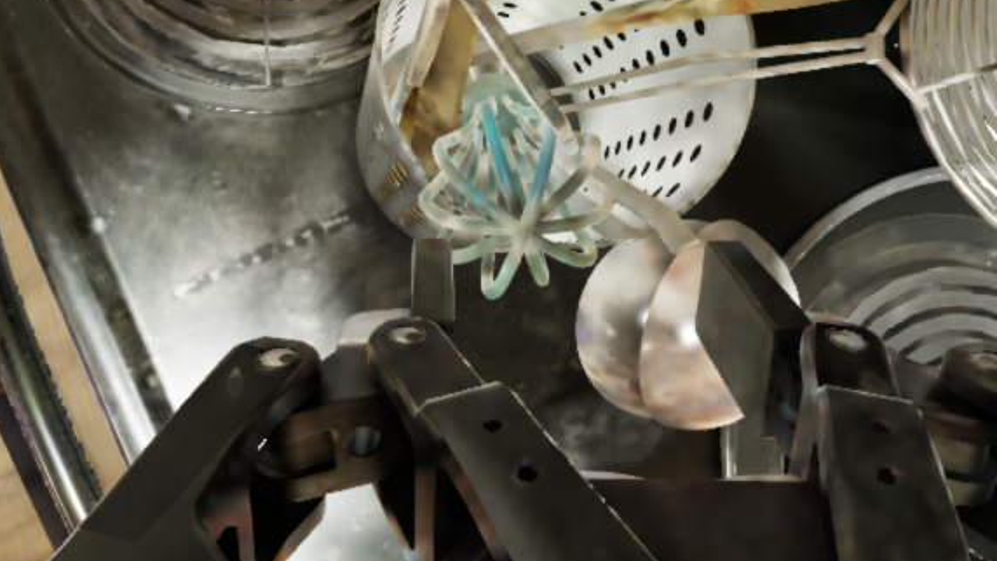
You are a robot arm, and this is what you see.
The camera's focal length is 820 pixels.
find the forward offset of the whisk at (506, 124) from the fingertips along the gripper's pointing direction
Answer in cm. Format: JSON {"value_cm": 13.0}
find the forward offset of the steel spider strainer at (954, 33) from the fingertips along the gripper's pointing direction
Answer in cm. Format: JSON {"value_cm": 6.2}
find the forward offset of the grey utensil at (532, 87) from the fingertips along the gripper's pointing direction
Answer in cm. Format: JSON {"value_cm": 1.8}
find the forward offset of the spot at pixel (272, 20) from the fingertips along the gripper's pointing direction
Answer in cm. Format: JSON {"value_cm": 30.6}
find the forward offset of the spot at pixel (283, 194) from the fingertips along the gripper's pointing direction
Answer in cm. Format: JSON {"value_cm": 23.6}
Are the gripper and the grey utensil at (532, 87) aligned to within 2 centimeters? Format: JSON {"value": false}
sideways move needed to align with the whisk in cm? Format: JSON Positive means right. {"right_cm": -0.1}
